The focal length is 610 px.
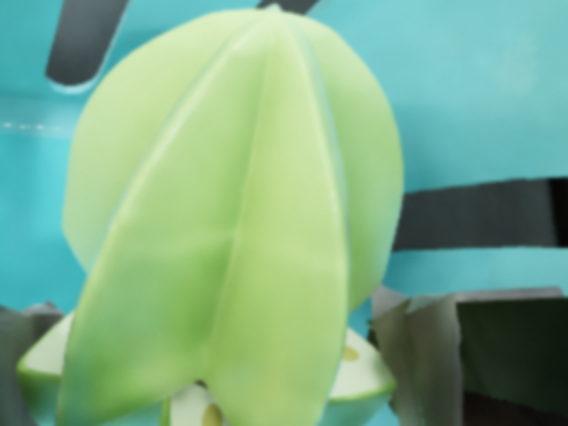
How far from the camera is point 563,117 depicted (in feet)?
0.330

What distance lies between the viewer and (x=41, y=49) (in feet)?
0.357

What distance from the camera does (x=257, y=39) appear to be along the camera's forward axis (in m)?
0.054

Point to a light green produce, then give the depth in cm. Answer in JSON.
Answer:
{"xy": [247, 149], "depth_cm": 5.9}

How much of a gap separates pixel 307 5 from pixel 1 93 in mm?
85

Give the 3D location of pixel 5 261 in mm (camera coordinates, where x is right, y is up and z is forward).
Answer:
(-60, -10, 127)

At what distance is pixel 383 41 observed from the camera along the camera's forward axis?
111mm

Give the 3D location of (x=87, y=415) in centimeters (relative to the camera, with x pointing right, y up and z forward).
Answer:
(-2.2, -2.2, 6.8)

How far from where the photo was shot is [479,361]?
7.2 cm

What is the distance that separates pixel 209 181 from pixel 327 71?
16mm

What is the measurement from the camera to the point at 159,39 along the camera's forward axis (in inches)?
2.42

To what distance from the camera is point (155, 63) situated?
0.062m

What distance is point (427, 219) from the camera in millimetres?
176
